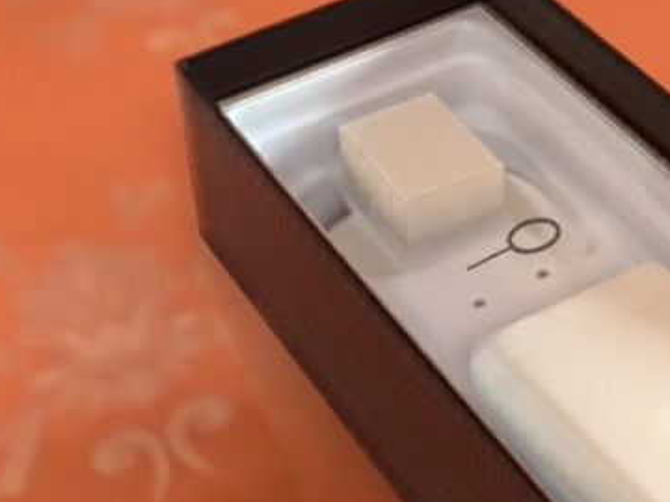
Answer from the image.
the small cream block near (458, 179) depth (from camera) (millimeters): 266
the cream rectangular block near (650, 348) depth value (millimeters): 237
the open phone box near (471, 469) to the cream rectangular block near (650, 348) dist (millimeters): 51
the small cream block near (458, 179) width across (millimeters): 35
